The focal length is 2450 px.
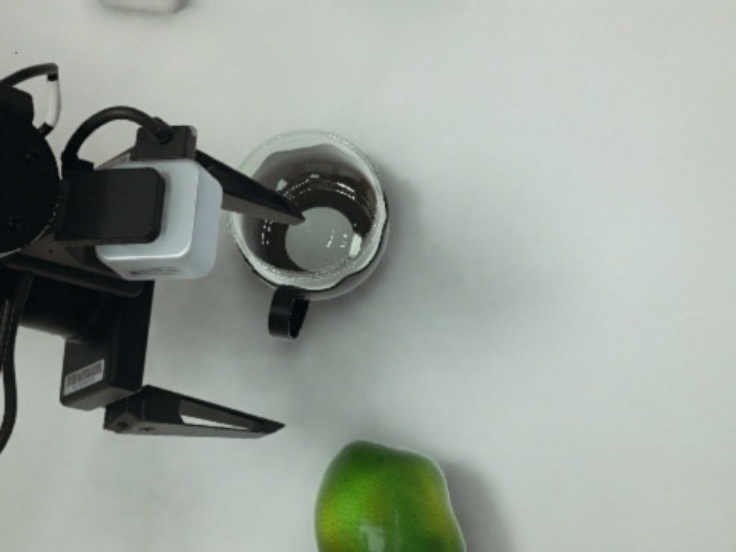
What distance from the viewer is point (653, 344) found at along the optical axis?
3.804 feet

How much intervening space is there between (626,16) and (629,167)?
8.1cm

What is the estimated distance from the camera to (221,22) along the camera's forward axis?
4.070ft

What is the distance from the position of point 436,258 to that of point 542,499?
0.428 ft

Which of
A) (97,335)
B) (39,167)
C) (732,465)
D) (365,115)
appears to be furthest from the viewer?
(365,115)

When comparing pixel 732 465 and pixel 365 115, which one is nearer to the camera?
pixel 732 465

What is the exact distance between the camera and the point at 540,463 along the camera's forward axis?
114.7 cm

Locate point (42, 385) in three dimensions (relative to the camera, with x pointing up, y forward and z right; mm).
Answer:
(-53, 1190, -158)

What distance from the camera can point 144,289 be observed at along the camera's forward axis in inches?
39.75

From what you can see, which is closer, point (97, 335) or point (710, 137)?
point (97, 335)

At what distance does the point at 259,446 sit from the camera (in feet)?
3.828

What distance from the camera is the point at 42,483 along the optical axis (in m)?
1.174

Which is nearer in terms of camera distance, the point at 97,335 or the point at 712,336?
the point at 97,335

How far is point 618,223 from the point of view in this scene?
1.181 m

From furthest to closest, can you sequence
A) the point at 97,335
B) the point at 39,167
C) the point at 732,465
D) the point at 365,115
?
the point at 365,115 > the point at 732,465 > the point at 97,335 > the point at 39,167

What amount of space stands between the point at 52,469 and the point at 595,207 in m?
0.290

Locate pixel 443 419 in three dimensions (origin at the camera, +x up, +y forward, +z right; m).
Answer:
(-0.068, 1.160, 0.036)

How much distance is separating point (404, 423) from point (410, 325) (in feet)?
0.160

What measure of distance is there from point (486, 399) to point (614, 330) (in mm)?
69

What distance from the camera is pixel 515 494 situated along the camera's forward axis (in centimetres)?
114.4

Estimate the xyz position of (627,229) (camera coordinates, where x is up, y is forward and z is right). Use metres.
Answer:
(0.023, 1.179, 0.125)

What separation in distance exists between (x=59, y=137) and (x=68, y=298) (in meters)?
0.250

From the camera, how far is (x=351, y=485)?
109.1 cm
